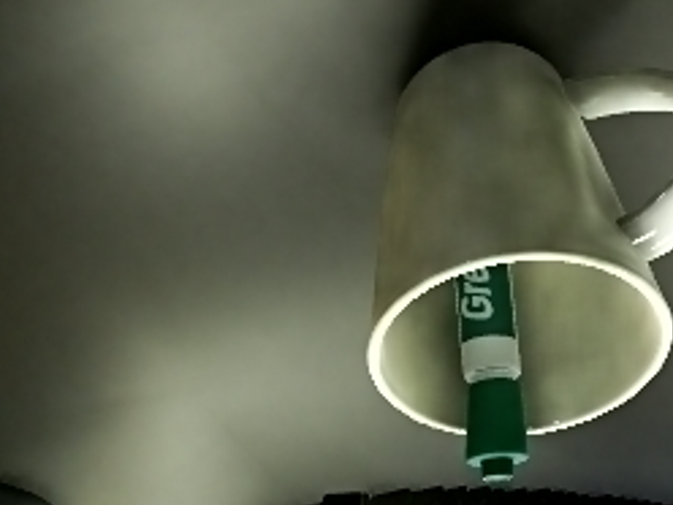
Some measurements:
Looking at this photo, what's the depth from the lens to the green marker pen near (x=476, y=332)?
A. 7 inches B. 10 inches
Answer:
B
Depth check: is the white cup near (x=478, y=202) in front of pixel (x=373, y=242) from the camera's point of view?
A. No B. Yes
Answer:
B
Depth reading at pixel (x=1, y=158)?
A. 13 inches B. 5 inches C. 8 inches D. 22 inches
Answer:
A
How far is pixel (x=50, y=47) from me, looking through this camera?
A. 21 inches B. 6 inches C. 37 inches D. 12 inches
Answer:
D
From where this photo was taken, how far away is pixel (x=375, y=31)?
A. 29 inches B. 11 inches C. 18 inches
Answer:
B
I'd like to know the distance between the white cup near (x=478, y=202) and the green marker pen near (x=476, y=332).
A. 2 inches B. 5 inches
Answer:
A
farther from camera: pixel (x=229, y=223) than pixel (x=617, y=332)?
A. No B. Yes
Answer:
B
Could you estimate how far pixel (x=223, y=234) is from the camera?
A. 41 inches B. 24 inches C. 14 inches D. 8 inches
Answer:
C
